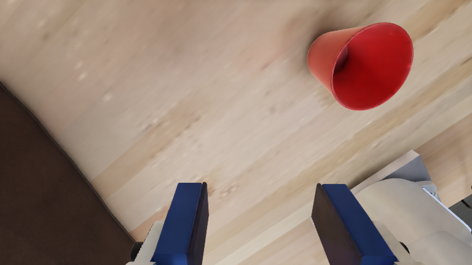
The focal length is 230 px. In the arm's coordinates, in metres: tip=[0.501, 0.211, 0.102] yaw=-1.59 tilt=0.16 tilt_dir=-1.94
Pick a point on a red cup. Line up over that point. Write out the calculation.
Red cup: at (341, 61)
Going straight down, the gripper lands at: (220, 81)
Error right in the image ≈ 0.148 m
Error up in the image ≈ 0.020 m
Image right, in the arm's axes = (cos(yaw), sin(yaw)) = (cos(-1.59), sin(-1.59)) = (-0.019, -1.000)
Image up, in the arm's axes = (-sin(yaw), cos(yaw)) = (1.000, -0.019)
Move = error right × image right + error up × image up = 0.148 × (-0.019, -1.000) + 0.020 × (1.000, -0.019) = (0.017, -0.148) m
Goal = tip + move = (0.501, 0.211) + (0.017, -0.148) = (0.518, 0.063) m
Distance to move = √(0.017² + (-0.148)²) = 0.149 m
Lined up to begin with (within 0.02 m)? 0.149 ≥ 0.02, so no
